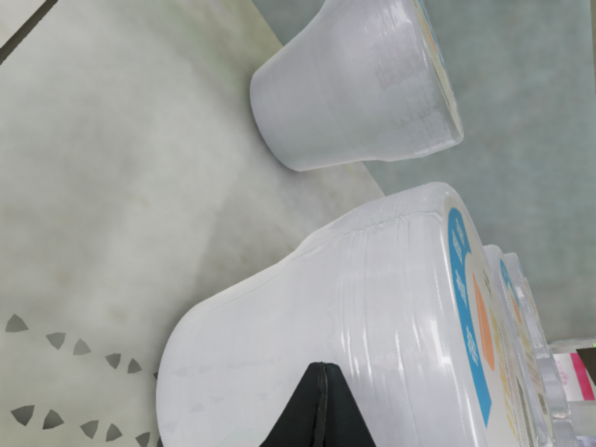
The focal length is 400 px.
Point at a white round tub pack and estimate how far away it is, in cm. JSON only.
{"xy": [349, 77], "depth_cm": 25.5}
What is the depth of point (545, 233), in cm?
65.8
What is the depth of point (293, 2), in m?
0.386
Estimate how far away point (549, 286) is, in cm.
79.9
